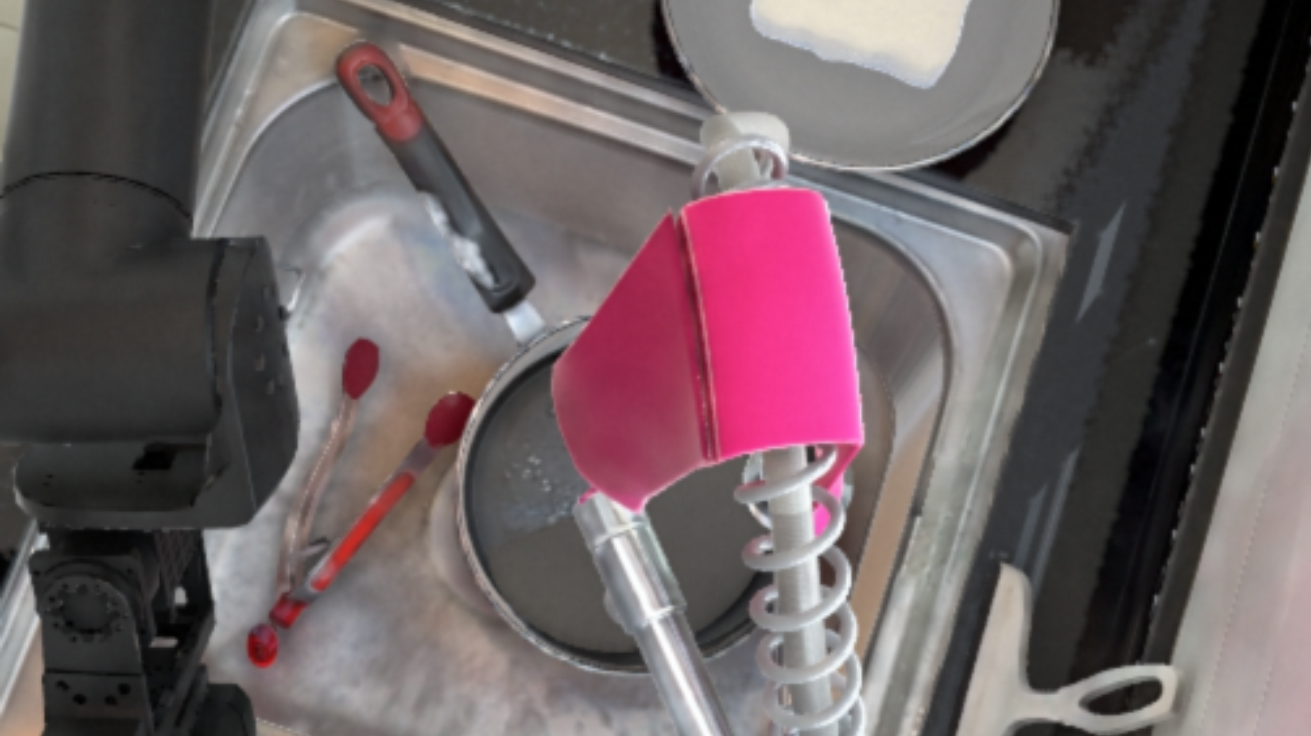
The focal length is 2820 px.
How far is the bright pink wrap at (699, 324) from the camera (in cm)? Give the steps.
Actual size ≈ 7.7 cm
Endpoints: (690, 203), (711, 464)
Size in the image = √((711 - 690)² + (464 - 203)²) = 262 px
Depth = focal length · actual size / size in the image = 2820 · 7.7 / 262 = 82.9 cm
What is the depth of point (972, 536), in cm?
140.2
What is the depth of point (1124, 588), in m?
1.385
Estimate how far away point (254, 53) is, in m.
1.430
